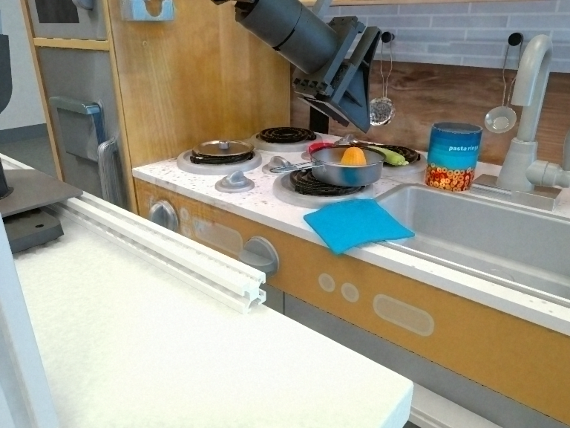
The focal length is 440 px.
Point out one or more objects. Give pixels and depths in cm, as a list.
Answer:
- silver lid [220,148]: 69.6 cm
- blue cloth [344,224]: 46.8 cm
- silver pot [352,175]: 53.3 cm
- tap spout [538,65]: 44.5 cm
- round hanging toy [388,105]: 74.3 cm
- silver ladle [505,117]: 63.8 cm

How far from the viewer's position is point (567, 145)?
502 mm

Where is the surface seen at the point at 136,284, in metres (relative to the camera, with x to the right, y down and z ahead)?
(-0.097, 0.046, 0.289)

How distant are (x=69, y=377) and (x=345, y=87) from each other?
1.312ft

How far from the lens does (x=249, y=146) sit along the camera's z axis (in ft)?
2.330

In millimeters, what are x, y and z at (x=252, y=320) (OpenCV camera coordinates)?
(-19, 62, 254)

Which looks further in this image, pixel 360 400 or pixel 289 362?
pixel 289 362

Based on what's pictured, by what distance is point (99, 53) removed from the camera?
0.643 meters

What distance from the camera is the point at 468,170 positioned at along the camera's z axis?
57.3cm

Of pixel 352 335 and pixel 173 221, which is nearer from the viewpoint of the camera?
pixel 352 335

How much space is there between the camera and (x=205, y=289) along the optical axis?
27.6 cm

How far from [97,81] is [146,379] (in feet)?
1.910

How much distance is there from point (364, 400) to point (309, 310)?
316mm

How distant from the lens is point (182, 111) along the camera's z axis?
719 millimetres

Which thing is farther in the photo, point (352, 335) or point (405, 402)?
point (352, 335)

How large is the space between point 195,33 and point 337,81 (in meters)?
0.316

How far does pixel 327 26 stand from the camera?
49.3 centimetres

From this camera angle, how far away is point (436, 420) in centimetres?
40.5
